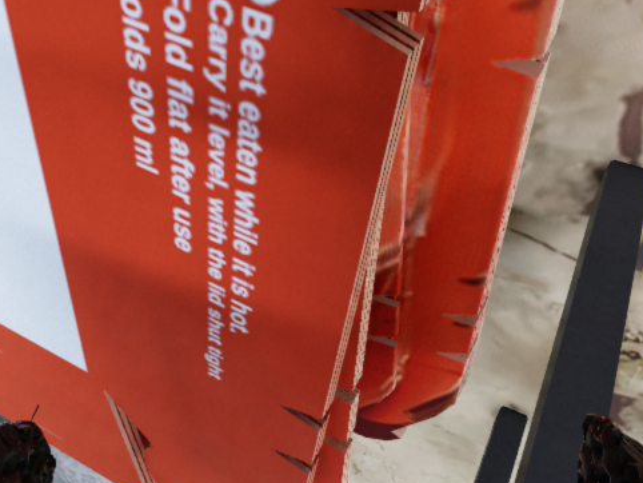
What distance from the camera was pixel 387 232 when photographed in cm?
19.8

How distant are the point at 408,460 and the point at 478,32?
1.145 meters

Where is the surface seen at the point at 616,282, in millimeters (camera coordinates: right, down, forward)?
(248, 34, 540)

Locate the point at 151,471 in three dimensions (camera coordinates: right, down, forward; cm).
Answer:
(-5.6, 7.6, 20.9)

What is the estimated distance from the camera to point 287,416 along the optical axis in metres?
0.148

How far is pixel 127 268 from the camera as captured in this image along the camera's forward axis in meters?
0.141

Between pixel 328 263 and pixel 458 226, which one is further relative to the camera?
pixel 458 226

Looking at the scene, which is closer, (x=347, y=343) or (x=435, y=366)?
(x=347, y=343)

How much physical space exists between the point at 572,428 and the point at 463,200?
1.002ft

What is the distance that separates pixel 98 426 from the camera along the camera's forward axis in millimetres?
206

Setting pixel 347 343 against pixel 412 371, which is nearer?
pixel 347 343

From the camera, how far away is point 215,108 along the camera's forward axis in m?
0.101

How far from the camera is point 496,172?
0.594 ft

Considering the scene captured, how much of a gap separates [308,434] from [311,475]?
24 mm

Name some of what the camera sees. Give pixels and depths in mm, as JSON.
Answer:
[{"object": "flattened box", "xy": [384, 28], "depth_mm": 83}]

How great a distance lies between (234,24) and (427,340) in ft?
0.548

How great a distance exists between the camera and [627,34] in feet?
1.981

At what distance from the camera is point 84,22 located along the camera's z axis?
4.05 inches
